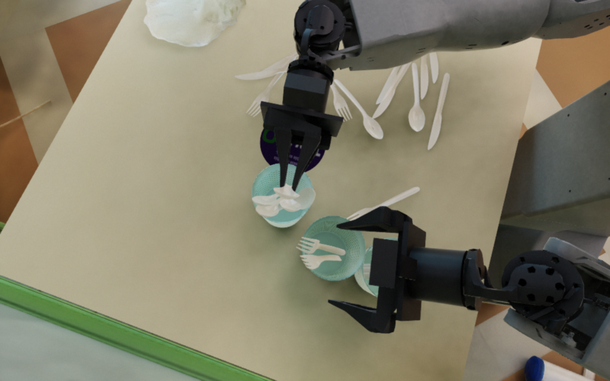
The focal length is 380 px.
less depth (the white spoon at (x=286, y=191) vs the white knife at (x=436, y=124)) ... The white spoon.
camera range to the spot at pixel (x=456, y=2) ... 49.3 cm.
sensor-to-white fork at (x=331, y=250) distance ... 61.2 cm.
